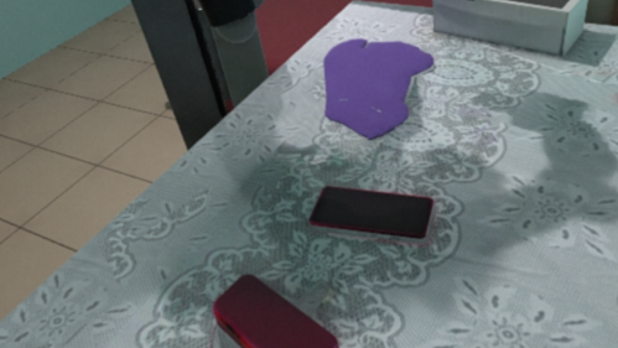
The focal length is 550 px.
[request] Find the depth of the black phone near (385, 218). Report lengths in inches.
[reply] 31
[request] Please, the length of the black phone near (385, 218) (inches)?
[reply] 7
